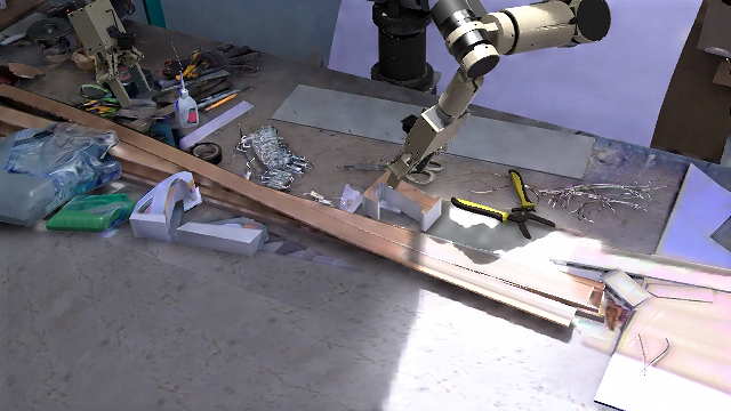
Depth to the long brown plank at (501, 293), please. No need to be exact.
159cm
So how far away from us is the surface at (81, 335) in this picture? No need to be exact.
157cm
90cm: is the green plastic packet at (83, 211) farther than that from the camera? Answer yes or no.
Yes
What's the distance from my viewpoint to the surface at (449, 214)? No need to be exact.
180cm
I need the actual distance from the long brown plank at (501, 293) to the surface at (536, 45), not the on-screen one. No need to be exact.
38cm
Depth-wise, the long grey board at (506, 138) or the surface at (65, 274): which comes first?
The surface at (65, 274)
